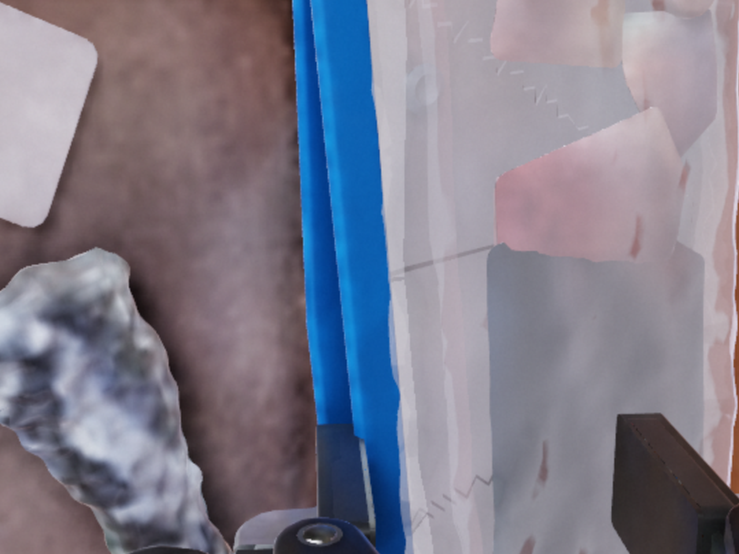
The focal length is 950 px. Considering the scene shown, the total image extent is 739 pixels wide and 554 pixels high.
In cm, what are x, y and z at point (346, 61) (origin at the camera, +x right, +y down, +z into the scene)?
(-0.4, -3.3, 14.5)

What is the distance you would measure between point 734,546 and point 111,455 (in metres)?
0.10

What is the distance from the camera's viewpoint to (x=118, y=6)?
0.16 metres

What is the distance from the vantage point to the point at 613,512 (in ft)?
0.57

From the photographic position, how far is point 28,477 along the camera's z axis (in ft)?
0.55

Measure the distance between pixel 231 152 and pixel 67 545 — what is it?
0.254ft

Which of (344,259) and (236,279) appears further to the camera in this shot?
(236,279)

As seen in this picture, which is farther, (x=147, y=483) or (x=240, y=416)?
(x=240, y=416)

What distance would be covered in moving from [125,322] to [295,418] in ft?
0.16

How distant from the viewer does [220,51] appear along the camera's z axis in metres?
0.17

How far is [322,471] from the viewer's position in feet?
0.48

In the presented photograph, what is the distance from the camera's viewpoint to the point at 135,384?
0.16 metres

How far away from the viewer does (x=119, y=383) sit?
0.515ft

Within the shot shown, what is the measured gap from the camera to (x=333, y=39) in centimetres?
14.3

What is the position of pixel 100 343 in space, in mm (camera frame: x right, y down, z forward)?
(-44, 11, 154)

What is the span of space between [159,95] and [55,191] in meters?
0.02
